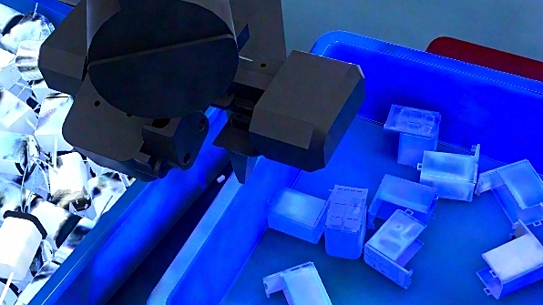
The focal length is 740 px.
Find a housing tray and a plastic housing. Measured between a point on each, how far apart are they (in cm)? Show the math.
Housing tray: at (527, 191), depth ≈ 53.1 cm
Plastic housing: at (349, 239), depth ≈ 53.4 cm
Difference in the image plane ≈ 13.1 cm
Depth difference = 53.4 - 53.1 = 0.3 cm
Total distance = √(difference in the image plane² + depth difference²) = √(13.1² + 0.3²) = 13.1 cm
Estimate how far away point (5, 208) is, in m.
0.581
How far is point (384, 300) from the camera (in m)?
0.535
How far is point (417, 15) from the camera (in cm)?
164.5
